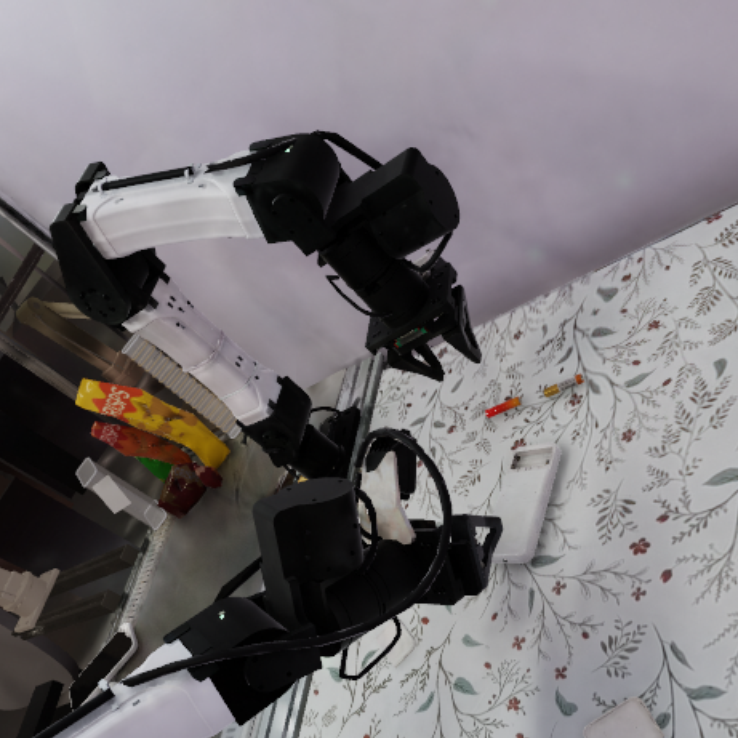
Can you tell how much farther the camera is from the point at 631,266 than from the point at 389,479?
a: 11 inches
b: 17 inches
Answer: a
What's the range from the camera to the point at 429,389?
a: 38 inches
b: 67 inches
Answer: a
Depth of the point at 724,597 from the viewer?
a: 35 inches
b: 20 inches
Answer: b
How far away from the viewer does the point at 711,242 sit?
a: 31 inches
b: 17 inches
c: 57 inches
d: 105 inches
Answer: a
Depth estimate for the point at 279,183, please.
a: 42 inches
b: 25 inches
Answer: b
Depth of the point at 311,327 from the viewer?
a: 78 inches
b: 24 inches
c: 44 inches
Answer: c
